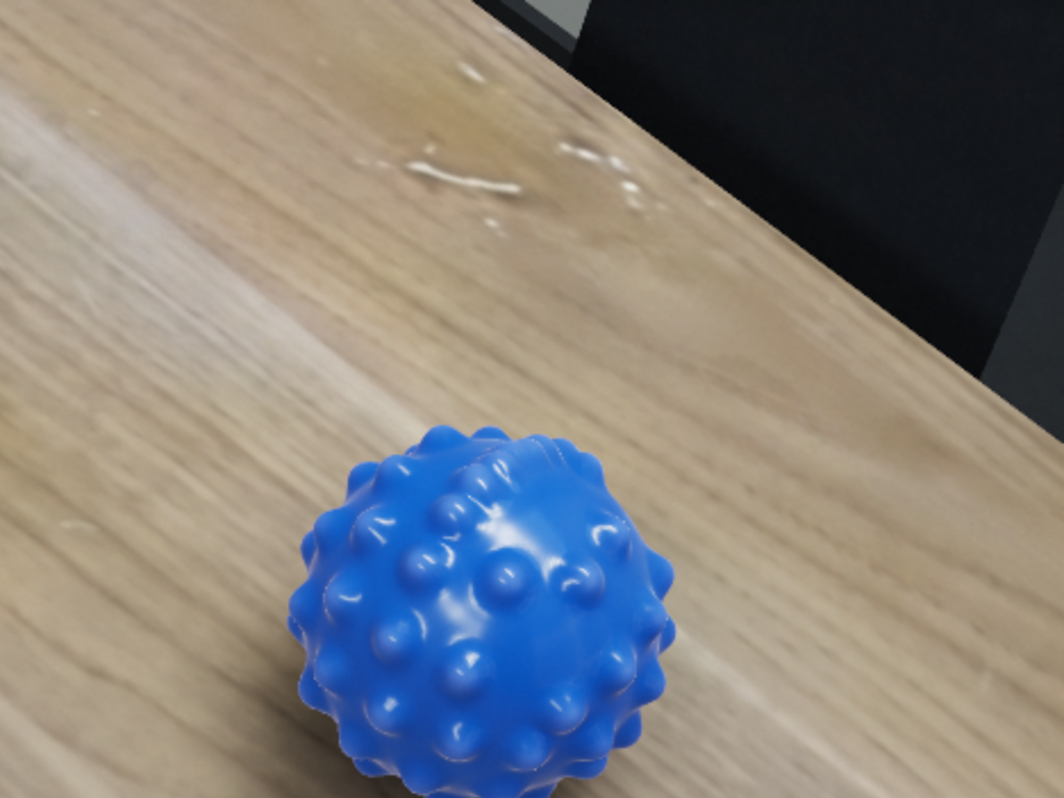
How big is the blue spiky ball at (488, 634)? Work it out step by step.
Actual span ≈ 6.1 cm
Edges: (368, 461), (589, 779)
Span in pixels = √((589 − 368)² + (779 − 461)²) = 387 px
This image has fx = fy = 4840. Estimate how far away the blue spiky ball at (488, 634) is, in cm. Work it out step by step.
Depth = focal length × actual span ÷ span in pixels = 4840 × 6.1 ÷ 387 = 76.3 cm
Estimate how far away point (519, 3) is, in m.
2.202
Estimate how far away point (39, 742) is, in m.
0.775
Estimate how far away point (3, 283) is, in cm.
85.0
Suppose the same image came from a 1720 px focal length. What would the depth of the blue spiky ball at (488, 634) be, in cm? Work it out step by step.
Depth = focal length × actual span ÷ span in pixels = 1720 × 6.1 ÷ 387 = 27.1 cm
